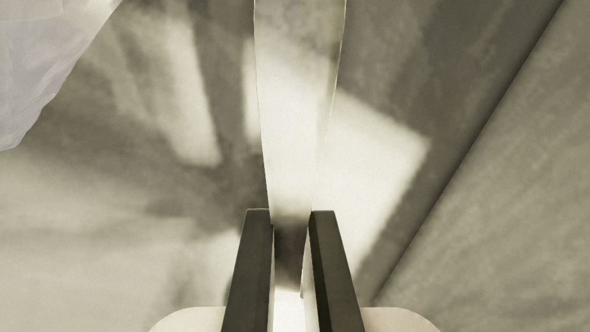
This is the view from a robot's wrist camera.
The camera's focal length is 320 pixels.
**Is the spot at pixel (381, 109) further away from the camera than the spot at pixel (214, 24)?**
yes

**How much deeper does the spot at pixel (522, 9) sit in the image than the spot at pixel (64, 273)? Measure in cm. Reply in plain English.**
The spot at pixel (522, 9) sits 2.1 cm further back.

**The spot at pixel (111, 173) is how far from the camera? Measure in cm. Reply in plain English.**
8.2 cm.

